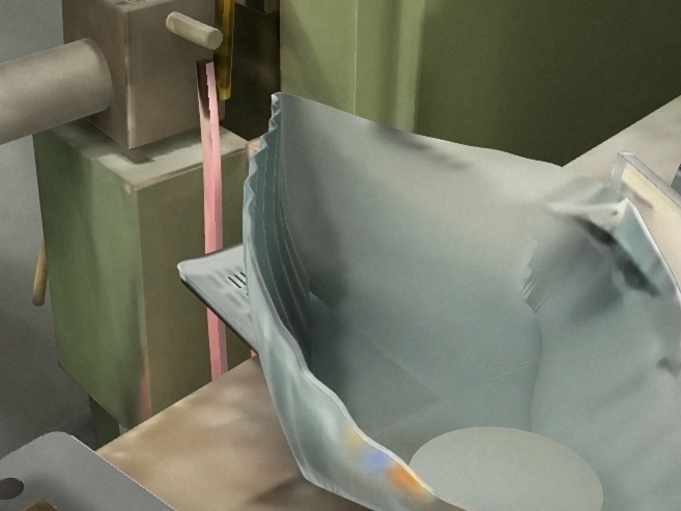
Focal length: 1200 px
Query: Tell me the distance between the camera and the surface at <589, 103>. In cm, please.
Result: 113.5 cm
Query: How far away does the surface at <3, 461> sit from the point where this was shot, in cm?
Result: 61.6 cm
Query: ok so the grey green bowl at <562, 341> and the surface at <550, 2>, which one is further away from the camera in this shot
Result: The surface at <550, 2>
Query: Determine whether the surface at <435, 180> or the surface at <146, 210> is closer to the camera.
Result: The surface at <435, 180>
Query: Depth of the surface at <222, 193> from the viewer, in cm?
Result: 103.6 cm
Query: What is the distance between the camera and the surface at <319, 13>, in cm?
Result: 92.9 cm
